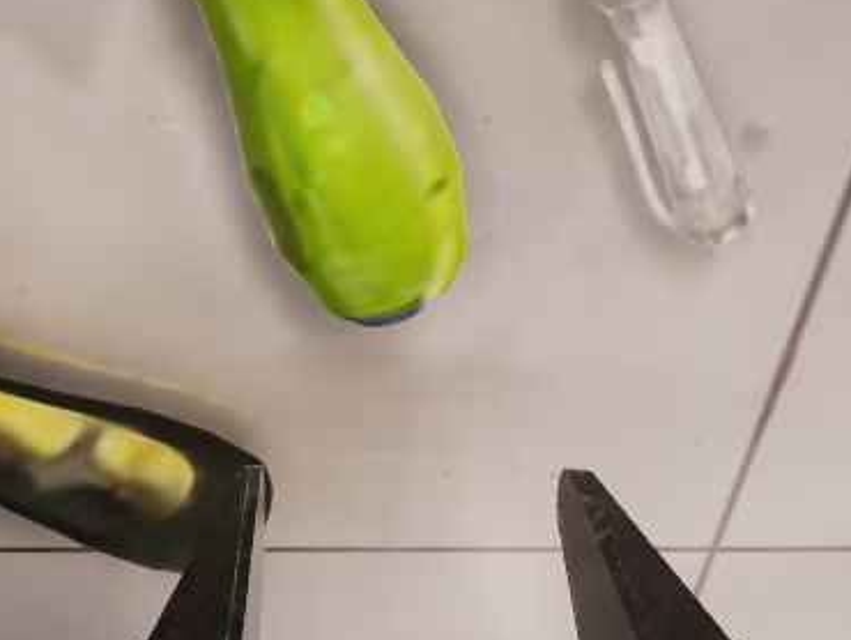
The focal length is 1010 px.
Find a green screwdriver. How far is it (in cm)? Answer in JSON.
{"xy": [313, 65], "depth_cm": 17.4}
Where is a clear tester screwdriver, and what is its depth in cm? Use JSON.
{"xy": [681, 130], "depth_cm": 19.3}
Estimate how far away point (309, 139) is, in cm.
17.7
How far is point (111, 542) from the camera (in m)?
0.249
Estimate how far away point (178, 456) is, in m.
0.249
